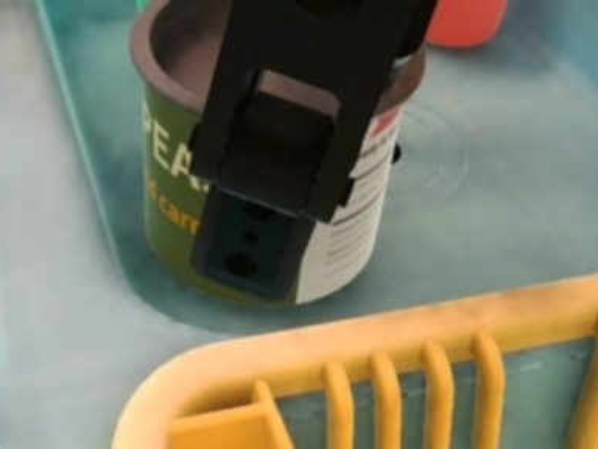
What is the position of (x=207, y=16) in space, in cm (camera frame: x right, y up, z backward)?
(-2.3, 5.2, -23.8)

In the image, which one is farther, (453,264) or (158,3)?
(453,264)

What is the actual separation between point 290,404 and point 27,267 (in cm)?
5.2

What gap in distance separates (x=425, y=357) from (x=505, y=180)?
0.467 feet

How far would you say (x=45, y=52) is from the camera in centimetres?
21.4

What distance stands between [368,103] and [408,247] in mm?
122

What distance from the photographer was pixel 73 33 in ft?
1.034

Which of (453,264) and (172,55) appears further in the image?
(453,264)

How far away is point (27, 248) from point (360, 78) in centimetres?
6.8

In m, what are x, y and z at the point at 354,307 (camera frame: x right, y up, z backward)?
(0.014, -0.021, -0.236)

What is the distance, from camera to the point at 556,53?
324 mm

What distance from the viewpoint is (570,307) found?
0.156 metres

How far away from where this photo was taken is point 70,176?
7.11 inches

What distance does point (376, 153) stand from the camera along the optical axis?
0.213 metres

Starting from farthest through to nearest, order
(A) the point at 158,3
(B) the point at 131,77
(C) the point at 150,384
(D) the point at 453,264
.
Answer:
(B) the point at 131,77 → (D) the point at 453,264 → (A) the point at 158,3 → (C) the point at 150,384

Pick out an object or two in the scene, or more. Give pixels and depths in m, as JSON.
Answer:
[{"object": "yellow dish rack", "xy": [262, 376], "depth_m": 0.141}]

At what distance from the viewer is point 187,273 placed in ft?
0.758

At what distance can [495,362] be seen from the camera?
0.148m
